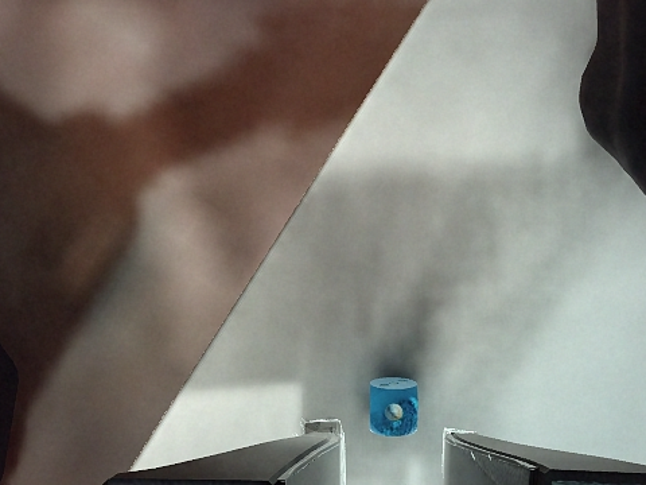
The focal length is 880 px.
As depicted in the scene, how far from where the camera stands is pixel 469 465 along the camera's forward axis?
17.2cm

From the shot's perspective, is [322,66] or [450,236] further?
[322,66]

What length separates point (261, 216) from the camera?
3.239 ft

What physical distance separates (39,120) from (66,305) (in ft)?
0.682

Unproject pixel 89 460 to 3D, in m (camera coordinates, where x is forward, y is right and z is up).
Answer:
(1.023, -0.267, -0.249)

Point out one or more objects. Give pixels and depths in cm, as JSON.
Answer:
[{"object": "blue die", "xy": [393, 400], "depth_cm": 22.6}]

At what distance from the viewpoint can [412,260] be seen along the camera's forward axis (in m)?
0.236

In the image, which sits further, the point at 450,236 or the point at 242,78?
the point at 242,78

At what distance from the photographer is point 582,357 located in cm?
23.5

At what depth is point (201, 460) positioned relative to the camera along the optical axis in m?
0.150

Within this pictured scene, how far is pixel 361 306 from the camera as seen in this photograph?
0.780ft

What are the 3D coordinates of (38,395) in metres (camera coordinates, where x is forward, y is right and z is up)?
(1.020, -0.324, -0.174)

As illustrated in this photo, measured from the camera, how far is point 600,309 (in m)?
0.234

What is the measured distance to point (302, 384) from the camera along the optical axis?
0.789 ft

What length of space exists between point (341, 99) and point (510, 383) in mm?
760

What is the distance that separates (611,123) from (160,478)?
0.340ft

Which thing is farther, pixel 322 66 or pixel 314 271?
pixel 322 66

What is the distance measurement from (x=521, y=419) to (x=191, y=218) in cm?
78.4
